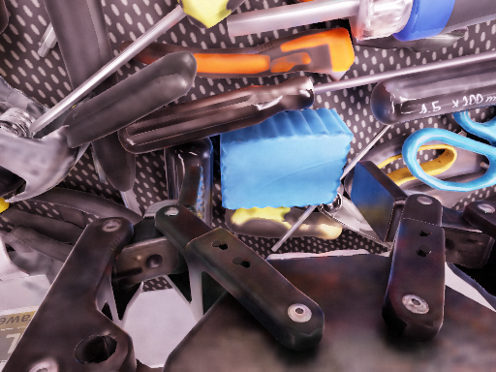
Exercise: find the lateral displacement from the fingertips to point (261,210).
5 mm left
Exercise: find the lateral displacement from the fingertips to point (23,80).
122 mm left
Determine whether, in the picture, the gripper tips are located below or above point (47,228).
above
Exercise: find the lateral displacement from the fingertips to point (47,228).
139 mm left
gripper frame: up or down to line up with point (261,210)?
down
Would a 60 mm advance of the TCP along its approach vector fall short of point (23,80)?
no
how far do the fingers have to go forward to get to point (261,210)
20 mm
